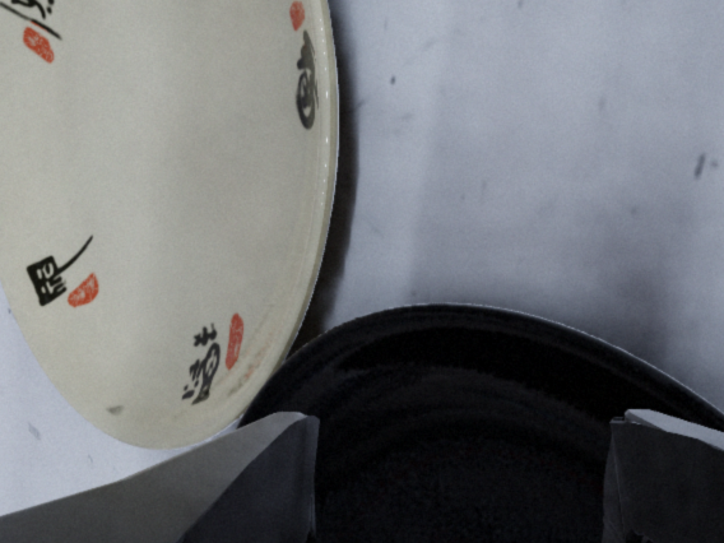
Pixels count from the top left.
Let me know the depth of the cream plate at x=152, y=64. Reply in plain English. The camera is 21.0 cm from the cream plate at x=152, y=64.
Of the spot at pixel x=564, y=161 and the spot at pixel x=106, y=18, which is a longer way from the camera? Reply in plain English. Farther: the spot at pixel x=106, y=18
How far away from the viewer does the spot at pixel x=251, y=72 sit? Reply in plain English. Around 18.4 cm.
For this image, is the spot at pixel x=193, y=75 less than 10 cm away from the camera? True or false? False
Of the spot at pixel x=571, y=91 and the spot at pixel x=154, y=217, is the latter farther from the camera? True or false? True
How far apart are the cream plate at x=152, y=64 and the spot at pixel x=154, y=217 in real space, point to point? Reply in plain English. About 3.7 cm.
